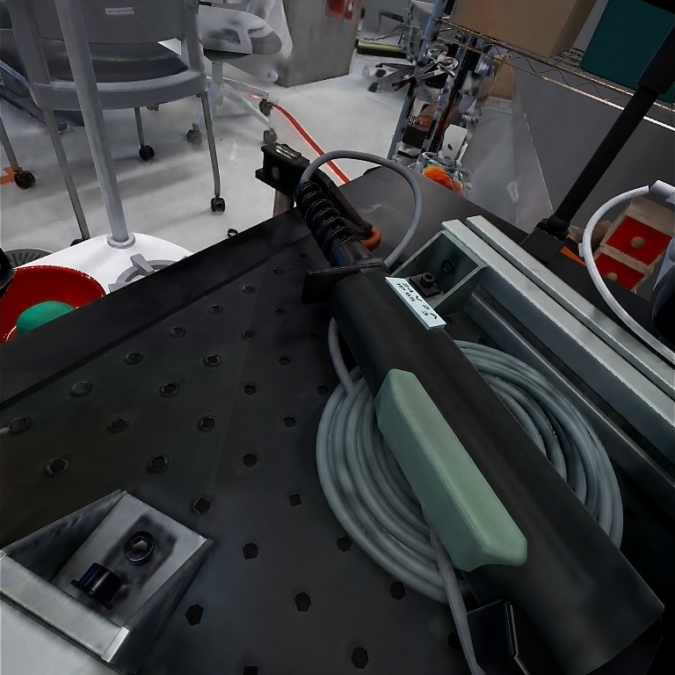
In three-dimensional space, how far apart are the enabling switch at [519, 540] and the grey cable at [342, 154]?

Roughly 258mm in a straight line.

In three-dimensional space, how far apart are pixel [138, 540] and pixel [47, 541]?

Roughly 27mm in a straight line.

In three-dimensional space, how far apart are pixel [40, 517] and pixel [369, 199]?

Roughly 308mm in a straight line.

